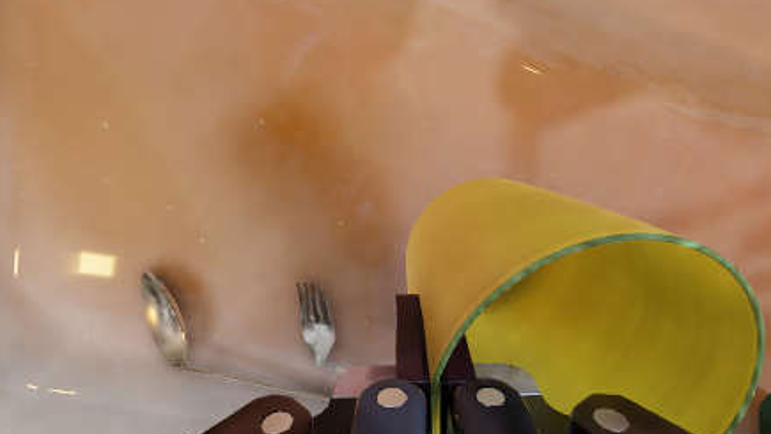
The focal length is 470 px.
Input: Compute the lateral displacement of the fork from the center of the fingertips. (in centimeters)
Output: Something like 5.4 cm left.
Input: So how far away from us is the fork in this picture (centimeters)?
Output: 30.5 cm.
Input: In the wrist camera image, does the gripper need to move up or down to point straight at the fork?
Output: It's down.
Input: gripper pushed 9 cm where it points... still short of the spoon?
Output: Yes.
Input: quick check: the spoon left or right of the tool tip
Output: Easy: left.
